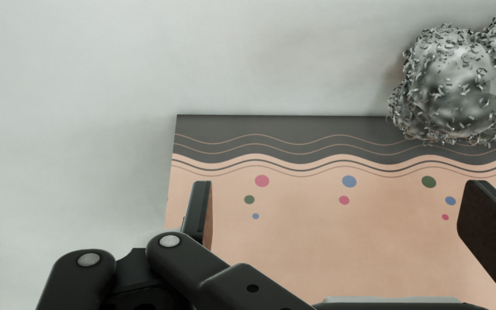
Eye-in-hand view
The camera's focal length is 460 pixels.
the spot at 294,99 left-right offset from the jaws ... Left by 3 millimetres
the spot at 472,151 left or right of hand ... Right
gripper advance to level with the spot at 294,99 ... 109 millimetres
fingertips to the spot at 144,71 along approach axis ... 97 millimetres
jaw tips to the spot at 472,151 forward along the approach axis ... 94 millimetres
wrist frame vert delta from the tool axis to the spot at 144,71 ... Up by 22 millimetres
